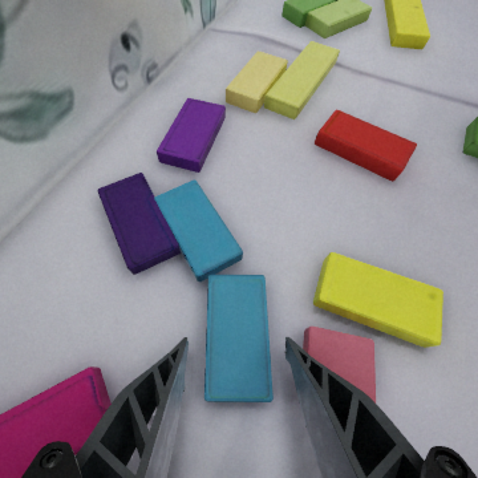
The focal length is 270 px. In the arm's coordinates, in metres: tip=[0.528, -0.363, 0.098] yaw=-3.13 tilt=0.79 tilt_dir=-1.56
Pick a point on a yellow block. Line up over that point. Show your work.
Yellow block: pixel (392, 294)
Where the gripper would land: (236, 351)
Offset right in the picture ~ 0.082 m
Offset up in the picture ~ 0.027 m
Picture right, in the arm's axes = (cos(yaw), sin(yaw)) = (cos(-3.13), sin(-3.13)) = (-1.000, -0.012)
Picture up, in the arm's axes = (-sin(yaw), cos(yaw)) = (0.012, -1.000)
Move = offset right * picture right + offset up * picture up = 0.082 * (-1.000, -0.012) + 0.027 * (0.012, -1.000) = (-0.082, -0.028) m
Target = tip + move = (0.528, -0.363) + (-0.082, -0.028) = (0.446, -0.391) m
Length of the move = sqrt((-0.082)**2 + (-0.028)**2) = 0.087 m
Already lined up (within 0.02 m)? 0.087 >= 0.02, so no
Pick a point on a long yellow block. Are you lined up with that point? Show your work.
Long yellow block: pixel (412, 13)
Where the gripper would land: (236, 351)
Offset right in the picture ~ 0.182 m
Offset up in the picture ~ 0.308 m
Picture right, in the arm's axes = (cos(yaw), sin(yaw)) = (cos(-3.13), sin(-3.13)) = (-1.000, -0.012)
Picture up, in the arm's axes = (-sin(yaw), cos(yaw)) = (0.012, -1.000)
Move = offset right * picture right + offset up * picture up = 0.182 * (-1.000, -0.012) + 0.308 * (0.012, -1.000) = (-0.178, -0.310) m
Target = tip + move = (0.528, -0.363) + (-0.178, -0.310) = (0.350, -0.673) m
Length of the move = sqrt((-0.178)**2 + (-0.310)**2) = 0.357 m
Lined up (within 0.02 m)? 0.357 >= 0.02, so no
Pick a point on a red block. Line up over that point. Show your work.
Red block: pixel (367, 145)
Where the gripper would land: (236, 351)
Offset right in the picture ~ 0.095 m
Offset up in the picture ~ 0.132 m
Picture right, in the arm's axes = (cos(yaw), sin(yaw)) = (cos(-3.13), sin(-3.13)) = (-1.000, -0.012)
Picture up, in the arm's axes = (-sin(yaw), cos(yaw)) = (0.012, -1.000)
Move = offset right * picture right + offset up * picture up = 0.095 * (-1.000, -0.012) + 0.132 * (0.012, -1.000) = (-0.093, -0.133) m
Target = tip + move = (0.528, -0.363) + (-0.093, -0.133) = (0.435, -0.496) m
Length of the move = sqrt((-0.093)**2 + (-0.133)**2) = 0.162 m
Already lined up (within 0.02 m)? 0.162 >= 0.02, so no
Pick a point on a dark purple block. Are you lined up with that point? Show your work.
Dark purple block: pixel (141, 240)
Where the gripper would land: (236, 351)
Offset right in the picture ~ -0.052 m
Offset up in the picture ~ 0.059 m
Picture right, in the arm's axes = (cos(yaw), sin(yaw)) = (cos(-3.13), sin(-3.13)) = (-1.000, -0.012)
Picture up, in the arm's axes = (-sin(yaw), cos(yaw)) = (0.012, -1.000)
Move = offset right * picture right + offset up * picture up = -0.052 * (-1.000, -0.012) + 0.059 * (0.012, -1.000) = (0.053, -0.058) m
Target = tip + move = (0.528, -0.363) + (0.053, -0.058) = (0.581, -0.421) m
Length of the move = sqrt(0.053**2 + (-0.058)**2) = 0.079 m
Lined up (within 0.02 m)? 0.079 >= 0.02, so no
